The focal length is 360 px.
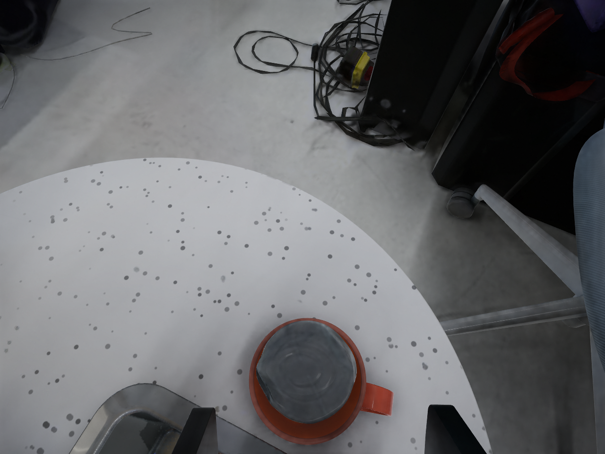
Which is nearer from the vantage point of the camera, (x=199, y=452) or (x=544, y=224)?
(x=199, y=452)

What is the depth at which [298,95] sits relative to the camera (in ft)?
3.656

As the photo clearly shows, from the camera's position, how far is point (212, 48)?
1.211 m

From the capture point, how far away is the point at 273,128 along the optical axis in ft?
3.448

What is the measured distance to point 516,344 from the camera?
0.776 m

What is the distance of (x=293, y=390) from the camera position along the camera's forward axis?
15.5 cm

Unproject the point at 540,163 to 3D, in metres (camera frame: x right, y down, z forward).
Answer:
(0.503, -0.134, 0.770)

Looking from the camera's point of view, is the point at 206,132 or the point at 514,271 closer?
the point at 514,271

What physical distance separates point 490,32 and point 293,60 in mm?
707

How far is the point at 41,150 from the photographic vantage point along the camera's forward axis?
3.286 feet

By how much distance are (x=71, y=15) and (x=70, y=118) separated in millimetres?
509

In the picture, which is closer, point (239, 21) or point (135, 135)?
point (135, 135)

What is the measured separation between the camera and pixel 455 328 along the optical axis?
669mm

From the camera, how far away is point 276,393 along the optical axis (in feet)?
0.505

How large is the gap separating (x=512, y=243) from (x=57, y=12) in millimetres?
1646

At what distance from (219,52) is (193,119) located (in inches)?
11.95

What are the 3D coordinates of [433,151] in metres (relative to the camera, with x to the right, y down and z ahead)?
(0.366, -0.211, 1.019)
